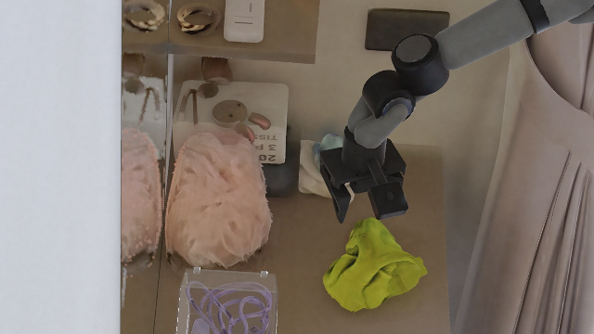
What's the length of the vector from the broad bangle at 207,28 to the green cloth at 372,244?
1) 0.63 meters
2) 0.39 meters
2)
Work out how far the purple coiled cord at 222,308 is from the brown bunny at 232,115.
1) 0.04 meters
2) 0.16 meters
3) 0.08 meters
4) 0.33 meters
4)
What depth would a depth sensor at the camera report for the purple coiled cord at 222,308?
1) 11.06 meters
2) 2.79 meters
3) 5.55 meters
2)
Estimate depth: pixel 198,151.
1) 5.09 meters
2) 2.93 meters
2)
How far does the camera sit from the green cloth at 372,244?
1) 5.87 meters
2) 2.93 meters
2)
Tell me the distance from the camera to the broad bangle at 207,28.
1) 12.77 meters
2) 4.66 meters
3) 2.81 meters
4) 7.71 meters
3)
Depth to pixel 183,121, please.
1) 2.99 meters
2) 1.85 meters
1)
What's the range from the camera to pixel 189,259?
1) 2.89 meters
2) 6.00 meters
1)
